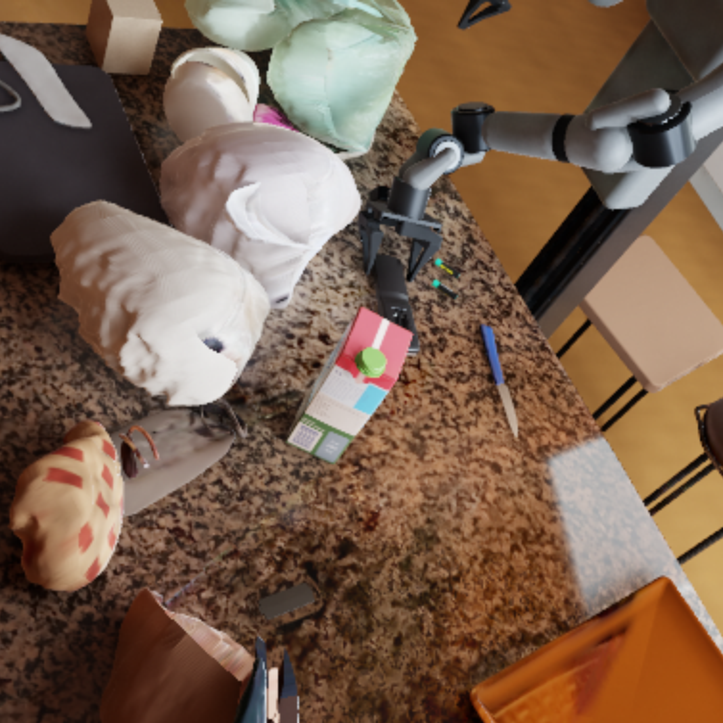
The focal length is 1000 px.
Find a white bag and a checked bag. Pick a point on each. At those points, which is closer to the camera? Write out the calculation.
White bag: at (137, 311), depth: about 110.7 cm
Checked bag: at (60, 486), depth: about 99.7 cm
Depths: 99.7 < 110.7
Closer to the camera: checked bag
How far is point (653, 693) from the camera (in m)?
1.354
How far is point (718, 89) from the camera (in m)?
1.291
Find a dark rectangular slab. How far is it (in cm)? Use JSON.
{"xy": [58, 173], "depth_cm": 130.2}
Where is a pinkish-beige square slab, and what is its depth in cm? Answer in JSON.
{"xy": [629, 302], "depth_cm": 228.4}
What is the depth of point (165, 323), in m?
1.110
